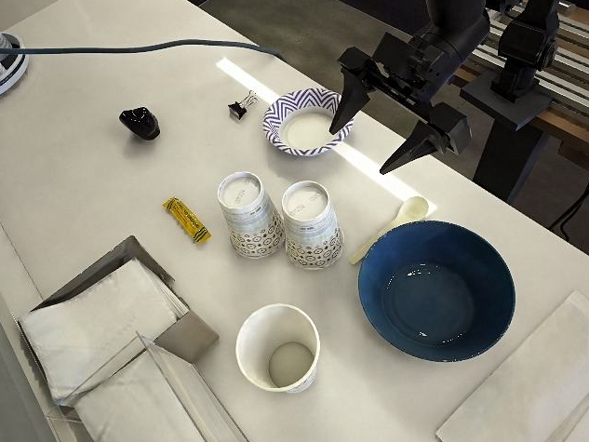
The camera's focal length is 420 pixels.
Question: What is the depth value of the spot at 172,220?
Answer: ~674 mm.

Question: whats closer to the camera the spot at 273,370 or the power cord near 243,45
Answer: The spot at 273,370.

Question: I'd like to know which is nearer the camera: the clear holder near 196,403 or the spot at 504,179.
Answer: The clear holder near 196,403.

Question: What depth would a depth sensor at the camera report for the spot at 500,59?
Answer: ~879 mm.

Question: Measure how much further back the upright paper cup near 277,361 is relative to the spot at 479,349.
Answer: ~74 mm.

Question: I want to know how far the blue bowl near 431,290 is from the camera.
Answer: ~549 mm.

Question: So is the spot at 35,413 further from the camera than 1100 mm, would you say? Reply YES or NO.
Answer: NO.

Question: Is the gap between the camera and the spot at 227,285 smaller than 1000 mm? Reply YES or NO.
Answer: YES.

